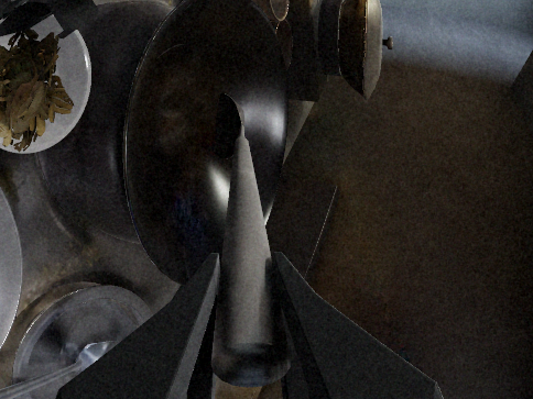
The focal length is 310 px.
- forward fingertip travel left to the stir fried food at (60, 102): 0.212 m
- claw alignment to the stir fried food at (60, 102): left: 0.199 m, then up: 0.018 m
